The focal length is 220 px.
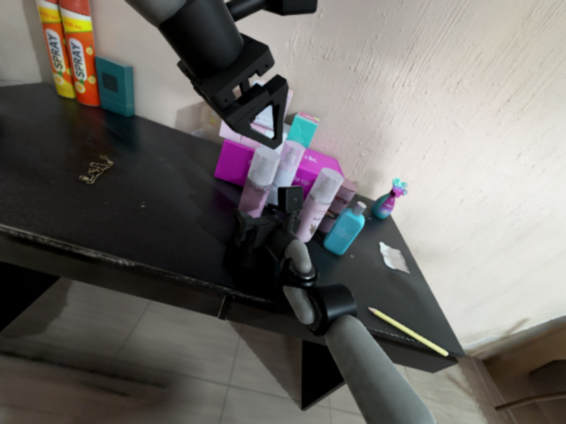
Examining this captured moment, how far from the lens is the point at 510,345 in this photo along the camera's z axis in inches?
53.70

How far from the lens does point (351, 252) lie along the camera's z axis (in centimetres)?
56.2

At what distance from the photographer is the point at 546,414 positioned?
1.092 metres

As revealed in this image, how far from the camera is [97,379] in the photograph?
0.816 m

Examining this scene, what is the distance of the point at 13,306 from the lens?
847mm

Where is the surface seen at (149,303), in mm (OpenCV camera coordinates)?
(-638, 439, 1072)

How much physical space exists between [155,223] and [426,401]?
1.547 metres

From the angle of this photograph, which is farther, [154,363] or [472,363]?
[472,363]

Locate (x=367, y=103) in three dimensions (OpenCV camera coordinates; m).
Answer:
(0.256, -0.328, 0.677)

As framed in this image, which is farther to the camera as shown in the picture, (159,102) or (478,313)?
(478,313)

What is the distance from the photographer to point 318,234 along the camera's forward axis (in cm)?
57.4

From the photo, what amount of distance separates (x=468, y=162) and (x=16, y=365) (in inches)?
66.98

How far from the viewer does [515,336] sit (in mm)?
1307

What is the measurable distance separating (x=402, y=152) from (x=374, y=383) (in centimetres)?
71.5

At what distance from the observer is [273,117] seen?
0.242m

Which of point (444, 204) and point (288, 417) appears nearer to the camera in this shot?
point (444, 204)

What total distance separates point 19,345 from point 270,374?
0.958 meters
